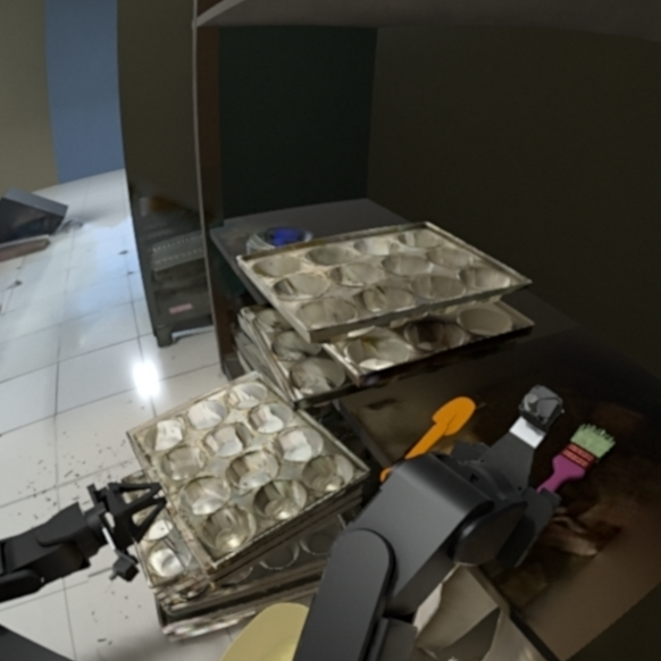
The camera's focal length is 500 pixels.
> Say the depth of the silver muffin tin at (235, 434). Round it. Spell it out.
Eighty-one centimetres.
> whats closer to the camera the surface at (626, 144) or the surface at (144, 34)
The surface at (626, 144).
> How far from the silver muffin tin at (235, 434) is the surface at (161, 292)? Round it. Spell it out.
Eighty-three centimetres.
> How far apart, point to point, are the surface at (316, 187) and the surface at (144, 34)? Round it. Spell it out.
Sixty-five centimetres.
> What is the depth value of the surface at (616, 72)? Round it. Spell it out.
Sixty centimetres.
